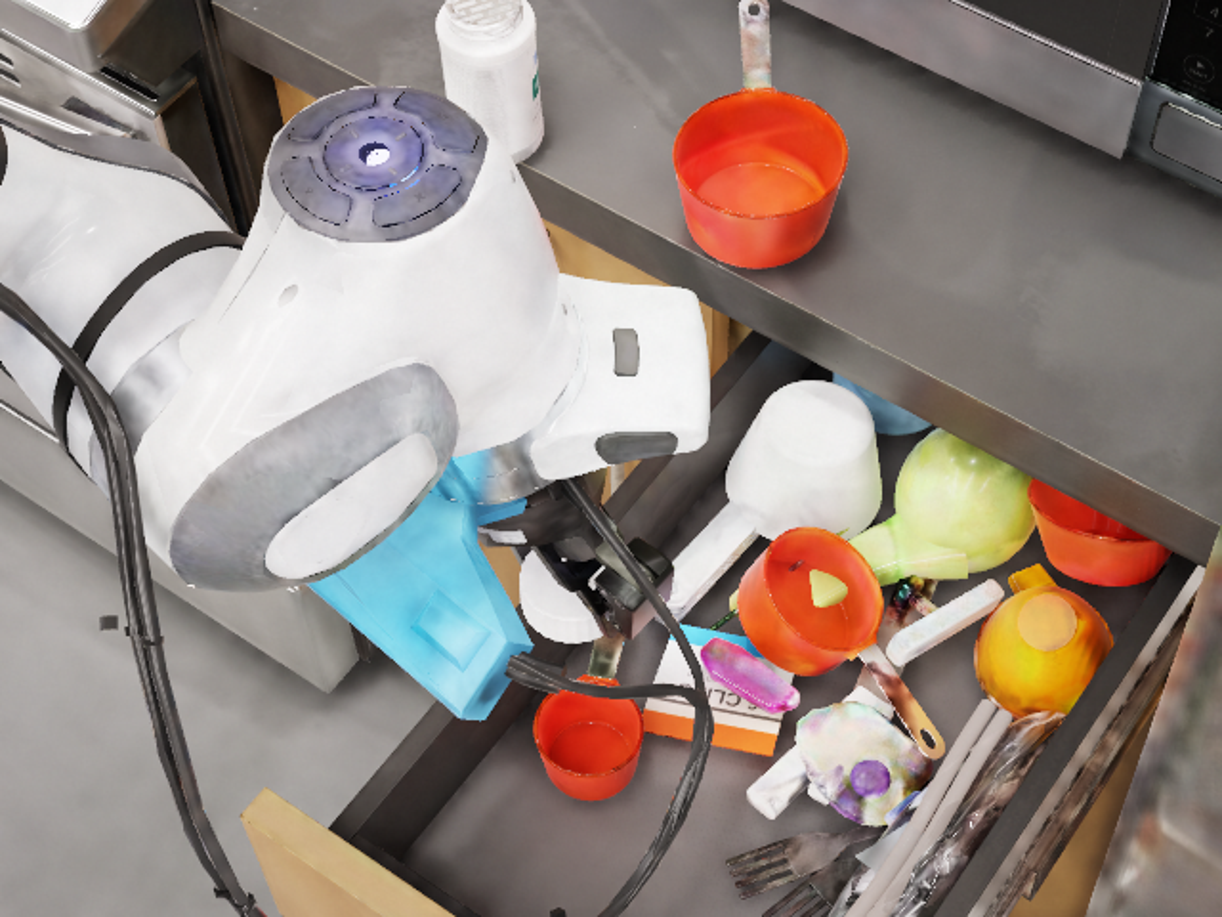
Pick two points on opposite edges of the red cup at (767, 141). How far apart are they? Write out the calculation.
Actual size ≈ 8.8 cm
Opposite edges: (697, 108), (842, 177)
Size in the image = sqrt((842 - 697)^2 + (177 - 108)^2) = 161 px
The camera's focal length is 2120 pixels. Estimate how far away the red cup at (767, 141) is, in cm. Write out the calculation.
Distance = focal length * actual size / size in the image = 2120 * 8.8 / 161 = 115.9 cm
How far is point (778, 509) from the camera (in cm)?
117.2
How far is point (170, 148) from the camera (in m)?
1.337
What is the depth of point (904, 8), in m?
1.174
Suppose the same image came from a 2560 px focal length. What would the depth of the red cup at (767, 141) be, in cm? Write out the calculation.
Distance = focal length * actual size / size in the image = 2560 * 8.8 / 161 = 139.9 cm
